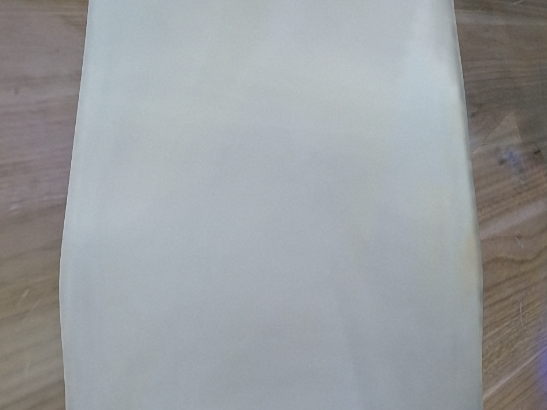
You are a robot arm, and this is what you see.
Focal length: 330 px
depth at the spot at pixel column 471, row 373: 6.9 centimetres
the spot at pixel column 147, row 93 depth value: 7.0 centimetres
d(the spot at pixel column 518, row 21, the spot at pixel column 441, row 145): 36.3 centimetres
the spot at pixel column 518, row 21 vs the spot at pixel column 272, row 57 closest: the spot at pixel column 272, row 57
the spot at pixel column 543, row 352 depth value: 28.3 centimetres
the spot at pixel column 441, row 145 camera depth: 7.4 centimetres
the spot at pixel column 303, row 223 camera distance: 6.9 centimetres
the spot at pixel column 471, row 373 distance from the spot at pixel column 303, row 223: 4.6 centimetres
